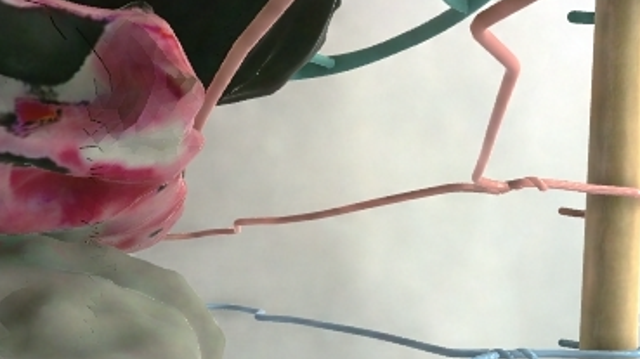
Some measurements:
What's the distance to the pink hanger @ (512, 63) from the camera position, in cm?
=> 19.5 centimeters
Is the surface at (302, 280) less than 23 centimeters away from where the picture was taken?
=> no
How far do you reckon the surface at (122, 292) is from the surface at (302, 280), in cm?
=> 27.2 centimeters
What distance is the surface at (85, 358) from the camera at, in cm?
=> 23.5 centimeters
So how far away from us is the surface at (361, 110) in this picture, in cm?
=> 60.0 centimeters
